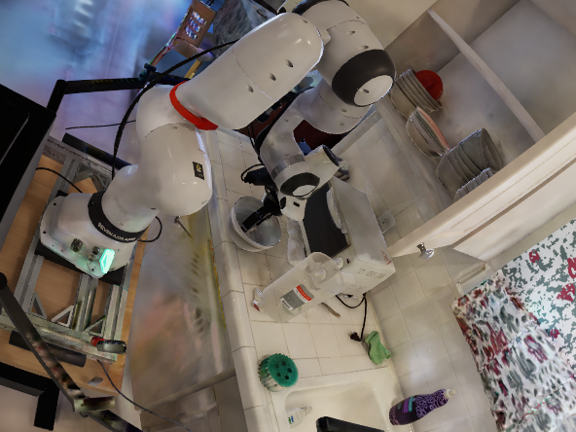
The frosted plastic pitcher at pixel [297, 296] is at a depth of 38.4in.
Looking through the camera, pixel [420, 73] is about 49.6in away.
In terms of distance to the camera, between the green scrubber at pixel [283, 376] and the dish soap at pixel [402, 413] the larger belongs to the dish soap.
The cabinet door at pixel [450, 234] appears at a camera distance of 29.9in.
Measured from the camera, the farther of pixel [480, 171] and pixel [13, 134] is pixel [480, 171].
Of pixel [176, 427] and pixel [57, 220], the more remote from the camera is pixel [176, 427].
